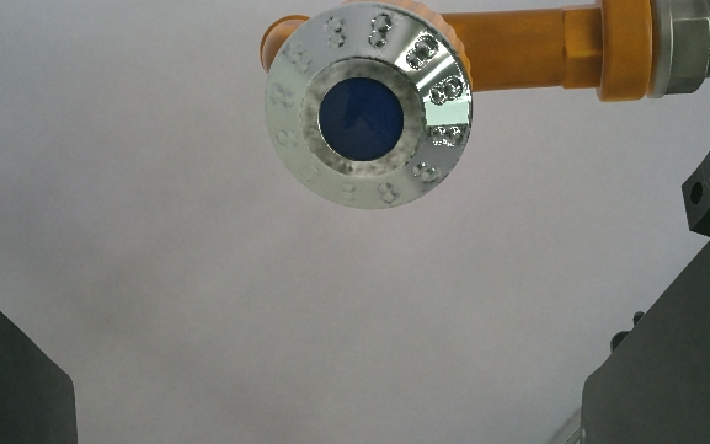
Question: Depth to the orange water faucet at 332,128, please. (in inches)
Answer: 6 in

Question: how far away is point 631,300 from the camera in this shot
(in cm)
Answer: 77 cm

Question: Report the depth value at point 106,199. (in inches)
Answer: 20 in

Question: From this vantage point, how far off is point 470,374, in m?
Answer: 0.71 m

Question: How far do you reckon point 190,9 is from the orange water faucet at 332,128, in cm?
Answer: 37 cm

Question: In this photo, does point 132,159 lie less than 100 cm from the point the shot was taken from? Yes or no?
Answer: yes

